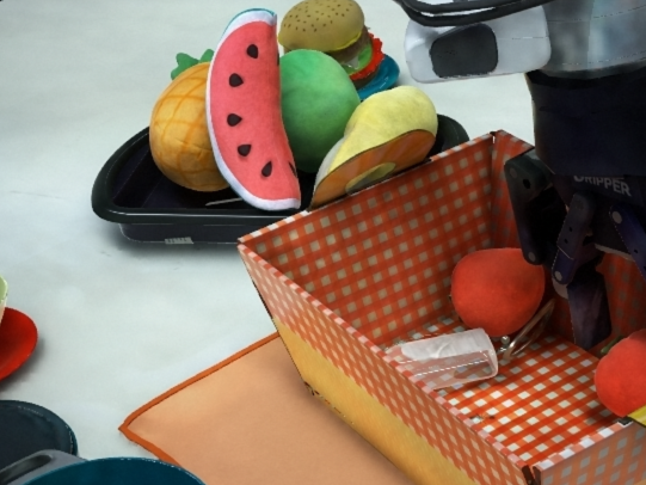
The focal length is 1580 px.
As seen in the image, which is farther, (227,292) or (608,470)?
(227,292)

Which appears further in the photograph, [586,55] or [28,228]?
[28,228]

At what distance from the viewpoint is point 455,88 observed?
3.957ft

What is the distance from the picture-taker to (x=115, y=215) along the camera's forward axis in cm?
103.6

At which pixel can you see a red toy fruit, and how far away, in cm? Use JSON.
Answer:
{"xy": [512, 286], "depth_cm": 85.9}

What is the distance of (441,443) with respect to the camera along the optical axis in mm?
731

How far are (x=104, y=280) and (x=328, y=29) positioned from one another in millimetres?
278

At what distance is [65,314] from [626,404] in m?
0.384

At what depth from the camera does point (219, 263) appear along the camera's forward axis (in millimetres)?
1026

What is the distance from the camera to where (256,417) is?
87.3cm

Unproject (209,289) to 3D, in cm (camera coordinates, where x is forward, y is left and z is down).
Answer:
(100.0, 7.2, 3.0)

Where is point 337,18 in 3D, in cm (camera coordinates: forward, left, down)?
(118.2, -1.1, -16.8)

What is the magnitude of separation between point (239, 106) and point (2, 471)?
1.149 ft

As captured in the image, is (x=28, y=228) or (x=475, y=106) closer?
(x=28, y=228)

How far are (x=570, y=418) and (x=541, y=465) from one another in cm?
17.2

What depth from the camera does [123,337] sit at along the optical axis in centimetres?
96.5

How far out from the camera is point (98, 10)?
144.6 centimetres

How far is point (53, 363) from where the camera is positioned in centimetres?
95.0
